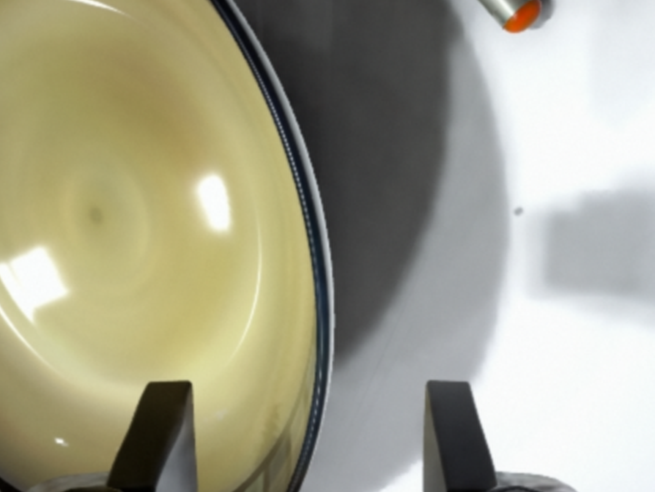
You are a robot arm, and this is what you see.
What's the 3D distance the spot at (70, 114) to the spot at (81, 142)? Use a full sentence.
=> The 3D distance between the spot at (70, 114) and the spot at (81, 142) comes to 8 millimetres.
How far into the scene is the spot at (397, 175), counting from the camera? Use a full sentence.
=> The distance from the camera to the spot at (397, 175) is 262 millimetres.
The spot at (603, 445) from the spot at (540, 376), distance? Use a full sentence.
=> The spot at (603, 445) and the spot at (540, 376) sit about 22 millimetres from each other.
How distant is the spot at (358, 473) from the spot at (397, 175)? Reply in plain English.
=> Straight-line distance, the spot at (397, 175) to the spot at (358, 473): 86 millimetres.
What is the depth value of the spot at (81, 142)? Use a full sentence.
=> Along the camera's viewing axis, the spot at (81, 142) is 290 millimetres out.
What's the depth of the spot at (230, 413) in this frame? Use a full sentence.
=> The picture puts the spot at (230, 413) at a depth of 282 millimetres.
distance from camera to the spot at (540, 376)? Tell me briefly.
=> The spot at (540, 376) is at a depth of 256 millimetres.
